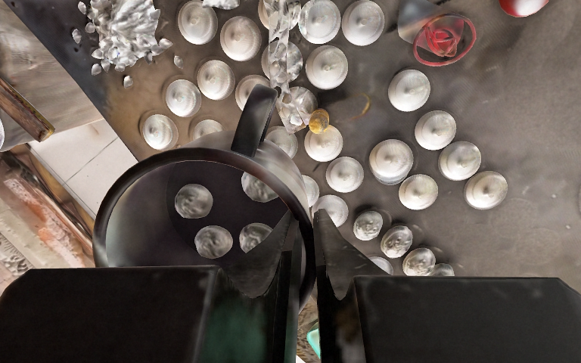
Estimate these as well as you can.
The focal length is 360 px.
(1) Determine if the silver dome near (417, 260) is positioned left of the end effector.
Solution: no
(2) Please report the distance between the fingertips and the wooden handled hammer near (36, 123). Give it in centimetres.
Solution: 44.5 cm
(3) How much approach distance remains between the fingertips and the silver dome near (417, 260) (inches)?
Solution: 2.0 in
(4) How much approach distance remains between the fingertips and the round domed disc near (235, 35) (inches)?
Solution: 5.8 in
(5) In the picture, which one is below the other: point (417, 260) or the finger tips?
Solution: point (417, 260)
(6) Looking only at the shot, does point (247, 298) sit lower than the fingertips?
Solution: yes
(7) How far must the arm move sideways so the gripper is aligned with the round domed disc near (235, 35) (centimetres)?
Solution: left by 4.7 cm
